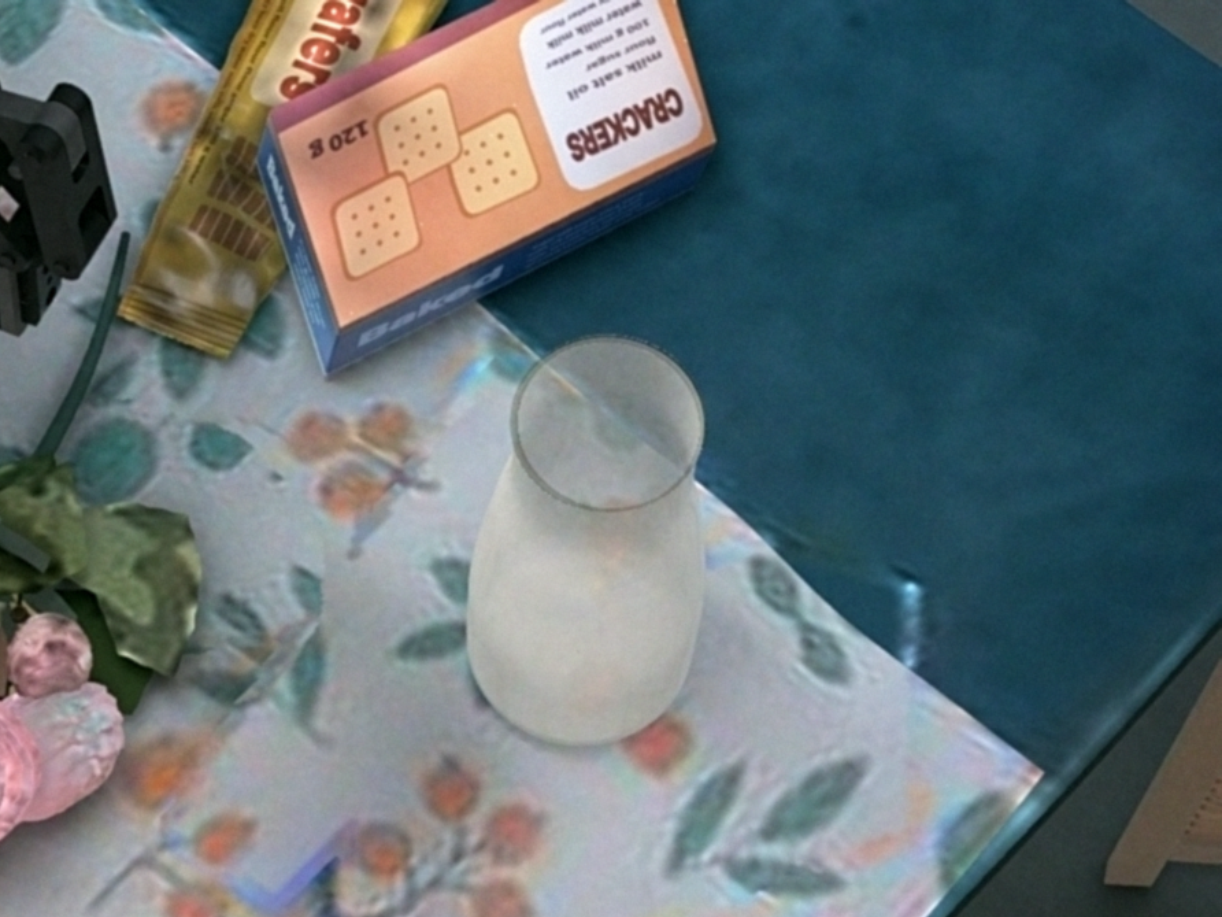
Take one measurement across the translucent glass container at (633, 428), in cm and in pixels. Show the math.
Actual span ≈ 7.7 cm
Opposite edges: (476, 540), (703, 540)
Span in pixels = 703 − 476 = 227 px
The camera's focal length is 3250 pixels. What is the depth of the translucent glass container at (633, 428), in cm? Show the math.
Depth = focal length × actual span / span in pixels = 3250 × 7.7 / 227 = 110.2 cm
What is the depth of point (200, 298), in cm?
121.3
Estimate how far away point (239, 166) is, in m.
1.230
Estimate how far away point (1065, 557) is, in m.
1.190
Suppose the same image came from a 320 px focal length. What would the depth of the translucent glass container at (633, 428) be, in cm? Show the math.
Depth = focal length × actual span / span in pixels = 320 × 7.7 / 227 = 10.9 cm
